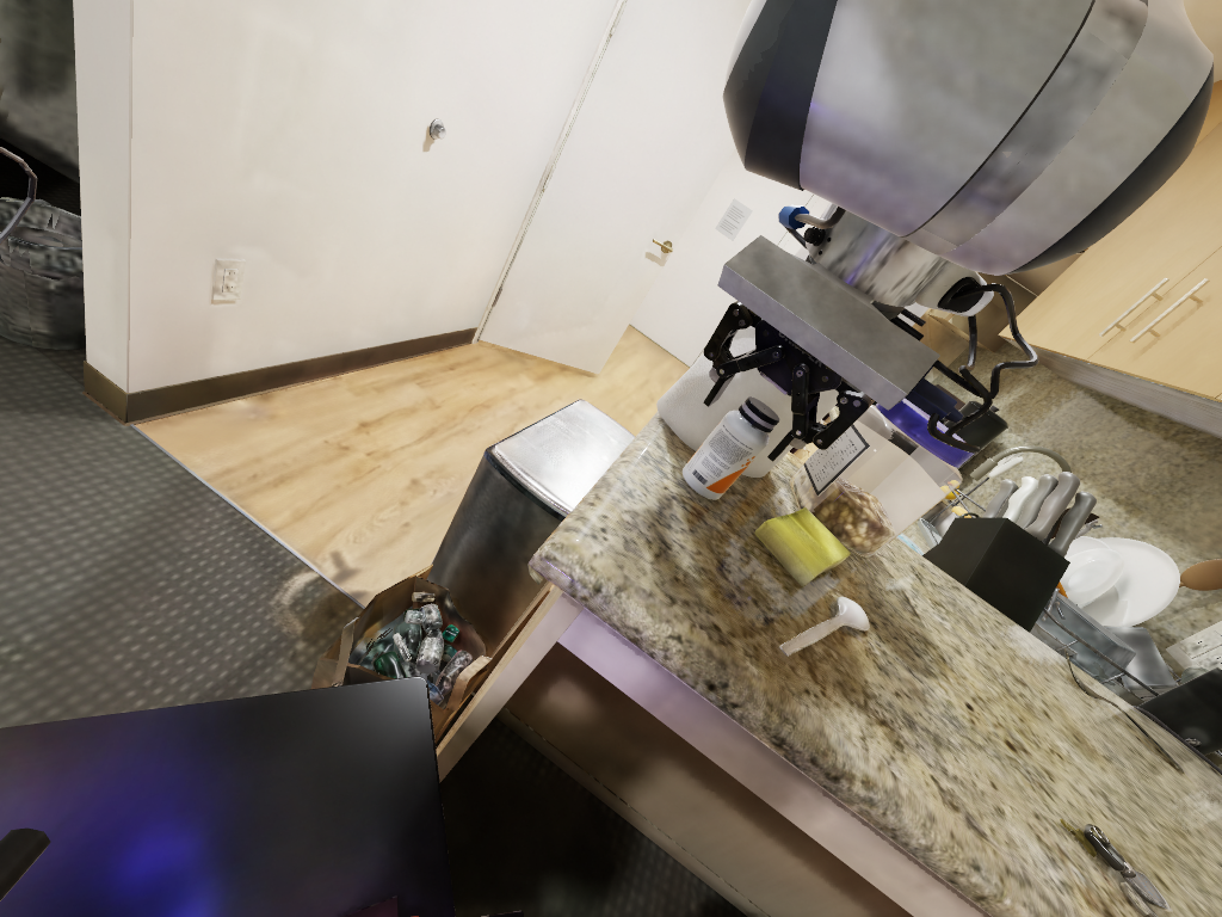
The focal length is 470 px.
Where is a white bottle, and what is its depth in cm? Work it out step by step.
Pixel: (747, 430)
Edges: (696, 491), (757, 415)
Span in the image = √((757 - 696)² + (491 - 415)²) = 97 px
Physical span ≈ 9.9 cm
Distance = focal length × physical span / span in the image = 470 × 9.9 / 97 = 48.0 cm
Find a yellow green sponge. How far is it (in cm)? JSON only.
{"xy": [808, 557], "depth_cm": 46.6}
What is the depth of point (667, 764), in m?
1.025
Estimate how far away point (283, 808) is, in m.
0.319
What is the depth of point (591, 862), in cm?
103.2
